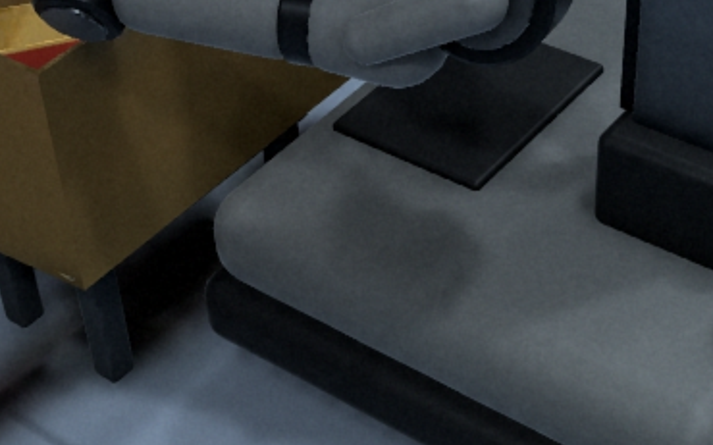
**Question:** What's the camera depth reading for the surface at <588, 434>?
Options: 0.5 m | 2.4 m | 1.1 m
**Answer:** 1.1 m

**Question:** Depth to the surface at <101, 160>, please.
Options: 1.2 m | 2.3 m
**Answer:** 1.2 m

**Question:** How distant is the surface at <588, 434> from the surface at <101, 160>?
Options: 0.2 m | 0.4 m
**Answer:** 0.4 m

